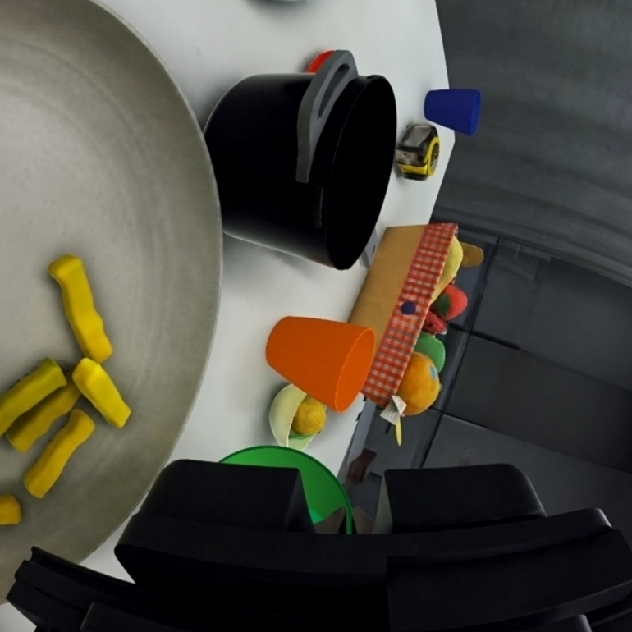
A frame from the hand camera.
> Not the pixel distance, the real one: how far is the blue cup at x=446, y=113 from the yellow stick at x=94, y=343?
about 53.3 centimeters
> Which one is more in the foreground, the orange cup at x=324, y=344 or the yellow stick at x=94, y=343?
the yellow stick
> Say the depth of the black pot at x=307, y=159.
about 14.2 centimeters
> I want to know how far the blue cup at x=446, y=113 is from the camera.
about 46.4 centimeters
